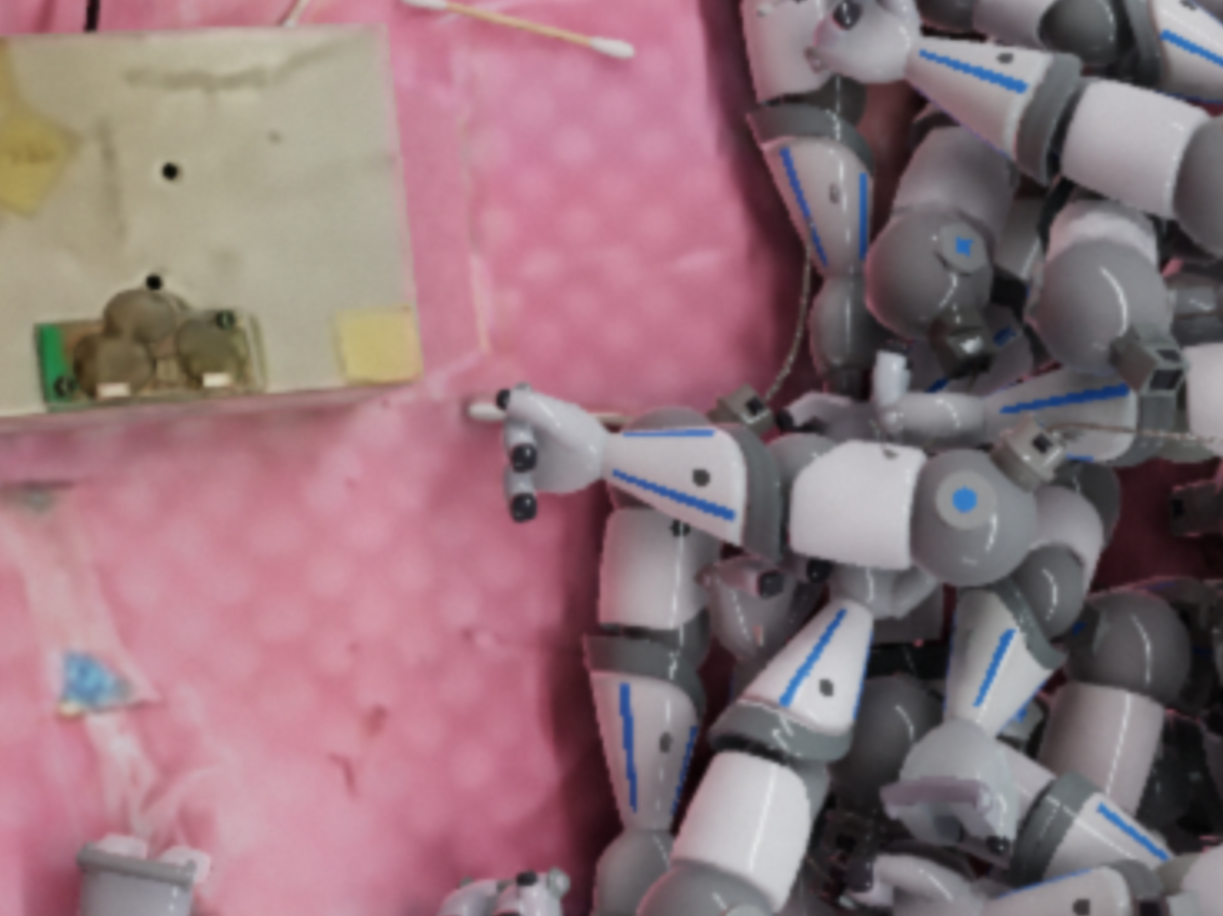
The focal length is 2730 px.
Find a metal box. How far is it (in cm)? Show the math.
Location: (241, 178)
Edge pixels: (125, 30), (159, 419)
Size in pixels = √((159 − 125)² + (419 − 30)²) = 390 px
True size ≈ 9.5 cm
Depth = focal length × true size ÷ size in pixels = 2730 × 9.5 ÷ 390 = 66.5 cm
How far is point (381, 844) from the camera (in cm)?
71.5
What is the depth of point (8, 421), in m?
0.655
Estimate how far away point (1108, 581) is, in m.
0.802
